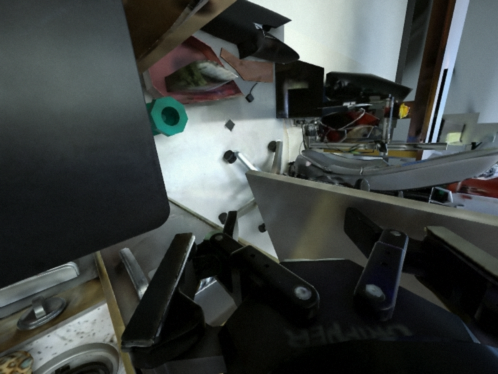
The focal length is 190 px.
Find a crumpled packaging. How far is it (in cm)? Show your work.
Position in the image: (192, 75)
Endpoints: (166, 76), (237, 76)
Apparent span = 237 - 166 = 71 px
True span ≈ 29.6 cm
Distance from the camera = focal length · true span / apparent span = 190 · 29.6 / 71 = 79.2 cm
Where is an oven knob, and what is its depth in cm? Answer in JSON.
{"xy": [31, 316], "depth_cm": 30.2}
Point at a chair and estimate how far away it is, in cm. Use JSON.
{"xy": [375, 177], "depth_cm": 89.7}
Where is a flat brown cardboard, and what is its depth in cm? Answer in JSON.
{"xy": [264, 75], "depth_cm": 120.7}
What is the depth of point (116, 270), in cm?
41.4
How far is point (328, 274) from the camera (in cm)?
8.5
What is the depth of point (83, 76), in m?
0.159
